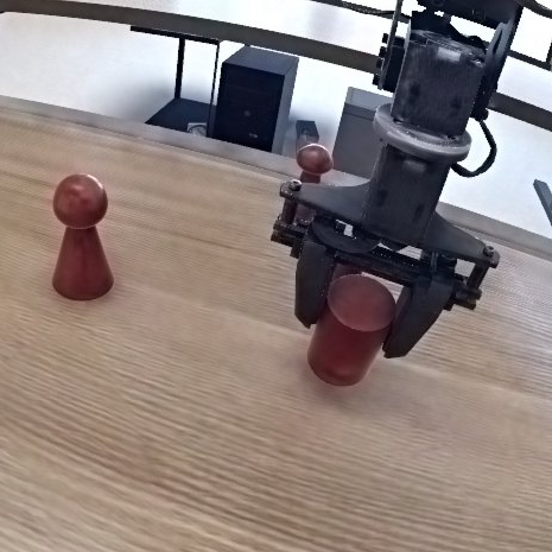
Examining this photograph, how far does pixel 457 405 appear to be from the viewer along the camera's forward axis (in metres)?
0.29

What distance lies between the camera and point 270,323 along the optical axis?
30.9 cm

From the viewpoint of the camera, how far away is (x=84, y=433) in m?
0.23

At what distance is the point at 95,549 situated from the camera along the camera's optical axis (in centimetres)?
18.4

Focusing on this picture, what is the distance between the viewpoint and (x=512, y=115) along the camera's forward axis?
0.36 metres

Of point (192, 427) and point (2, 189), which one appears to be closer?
point (192, 427)

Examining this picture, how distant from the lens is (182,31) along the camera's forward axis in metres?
0.38

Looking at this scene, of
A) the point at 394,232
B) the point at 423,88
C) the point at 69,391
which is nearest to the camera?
the point at 423,88

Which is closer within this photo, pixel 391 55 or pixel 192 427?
pixel 391 55

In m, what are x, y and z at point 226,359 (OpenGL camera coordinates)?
(-0.026, -0.045, -0.281)

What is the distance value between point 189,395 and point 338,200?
0.12 metres

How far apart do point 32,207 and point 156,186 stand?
0.325ft

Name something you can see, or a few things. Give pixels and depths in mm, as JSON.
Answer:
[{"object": "red cylinder", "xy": [340, 348], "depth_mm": 246}]

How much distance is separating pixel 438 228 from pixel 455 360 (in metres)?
0.12

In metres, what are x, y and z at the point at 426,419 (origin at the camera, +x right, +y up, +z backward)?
(0.084, -0.078, -0.275)

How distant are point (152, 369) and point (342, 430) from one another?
10.3 cm

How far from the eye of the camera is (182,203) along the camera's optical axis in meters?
0.39

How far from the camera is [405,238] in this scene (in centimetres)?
21.5
